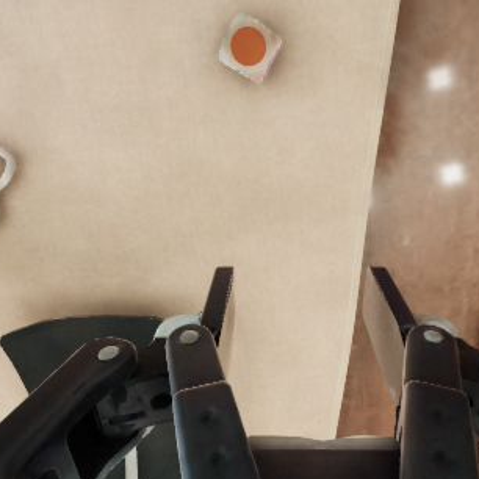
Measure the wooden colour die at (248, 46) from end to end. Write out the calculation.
Physical size: about 2.1 cm
Endpoints: (227, 34), (273, 60)
Size in the image = sqrt((273 - 227)^2 + (60 - 34)^2) = 53 px
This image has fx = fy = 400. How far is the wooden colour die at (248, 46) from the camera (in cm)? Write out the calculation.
Distance = focal length * physical size / size in the image = 400 * 2.1 / 53 = 15.8 cm
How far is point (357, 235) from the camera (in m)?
0.213
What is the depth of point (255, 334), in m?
0.233
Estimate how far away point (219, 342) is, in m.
0.106
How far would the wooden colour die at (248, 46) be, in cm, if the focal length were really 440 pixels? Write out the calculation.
Distance = focal length * physical size / size in the image = 440 * 2.1 / 53 = 17.4 cm
